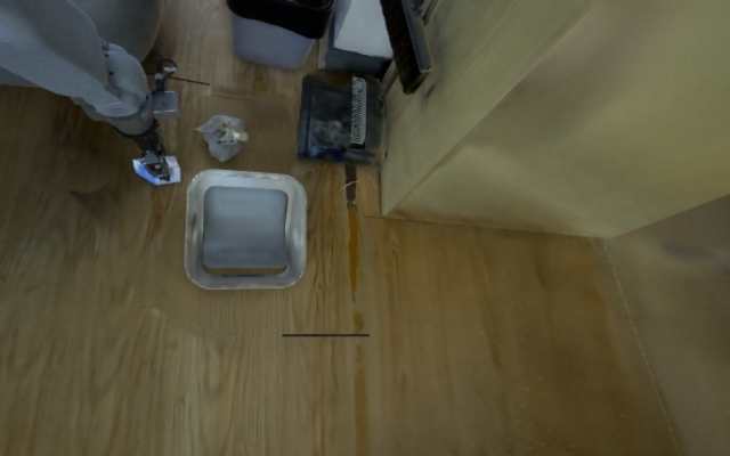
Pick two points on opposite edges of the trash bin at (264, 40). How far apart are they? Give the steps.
Actual span ≈ 19.5 cm
Edges: (231, 33), (306, 58)
Apparent span = √((306 - 231)² + (58 - 33)²) = 79 px
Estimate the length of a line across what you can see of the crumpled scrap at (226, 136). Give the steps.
Actual span ≈ 9.7 cm
Edges: (213, 116), (237, 153)
Apparent span = √((237 - 213)² + (153 - 116)²) = 44 px
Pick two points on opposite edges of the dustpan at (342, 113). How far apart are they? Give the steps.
Actual span ≈ 22.5 cm
Edges: (300, 110), (383, 117)
Apparent span = √((383 - 300)² + (117 - 110)²) = 83 px
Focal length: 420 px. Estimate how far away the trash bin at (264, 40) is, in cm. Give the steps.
Depth = focal length · actual span / apparent span = 420 · 19.5 / 79 = 103.7 cm
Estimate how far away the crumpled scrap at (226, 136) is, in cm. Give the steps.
Depth = focal length · actual span / apparent span = 420 · 9.7 / 44 = 92.6 cm
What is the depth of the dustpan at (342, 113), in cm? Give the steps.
Depth = focal length · actual span / apparent span = 420 · 22.5 / 83 = 113.9 cm
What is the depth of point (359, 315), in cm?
98.7
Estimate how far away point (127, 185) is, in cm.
91.2
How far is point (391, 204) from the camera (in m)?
1.064
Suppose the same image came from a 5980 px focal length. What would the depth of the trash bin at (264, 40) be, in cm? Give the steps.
Depth = focal length · actual span / apparent span = 5980 · 19.5 / 79 = 1476.1 cm
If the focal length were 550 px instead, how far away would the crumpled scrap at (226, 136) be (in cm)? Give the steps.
Depth = focal length · actual span / apparent span = 550 · 9.7 / 44 = 121.2 cm
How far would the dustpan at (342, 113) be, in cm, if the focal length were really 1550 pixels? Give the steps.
Depth = focal length · actual span / apparent span = 1550 · 22.5 / 83 = 420.2 cm
